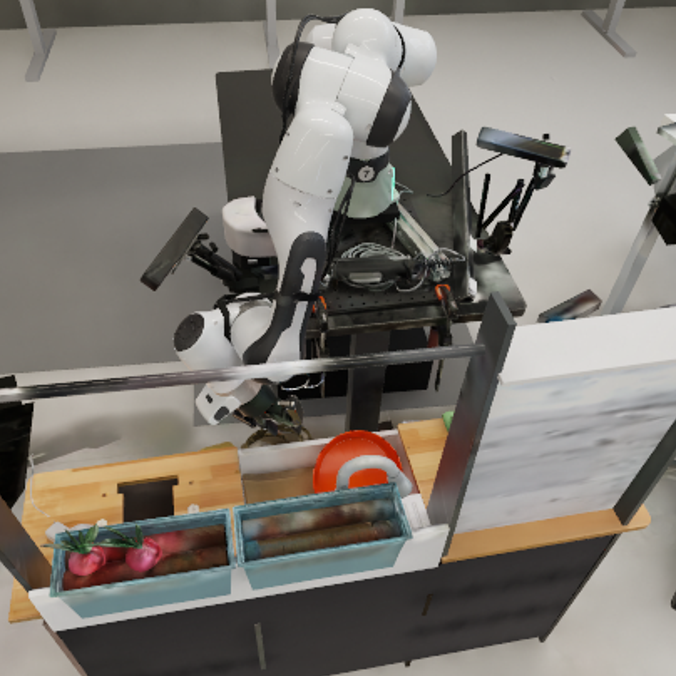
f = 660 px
Measured from the camera, the farther of the gray faucet at x=365, y=462 and the spot at pixel x=578, y=270 is the spot at pixel x=578, y=270.
Measured from the camera, the farther of the spot at pixel x=472, y=581 and the teal planter at x=263, y=532 is the spot at pixel x=472, y=581.
Measured from the camera, the farther of the spot at pixel x=671, y=624 and the spot at pixel x=288, y=563 is the spot at pixel x=671, y=624.
Measured from the camera, the farther of the spot at pixel x=509, y=417 and the spot at pixel x=138, y=218 is the spot at pixel x=138, y=218.
Measured from the camera, the farther of the spot at pixel x=74, y=409 and the radish at x=138, y=553 is the spot at pixel x=74, y=409.
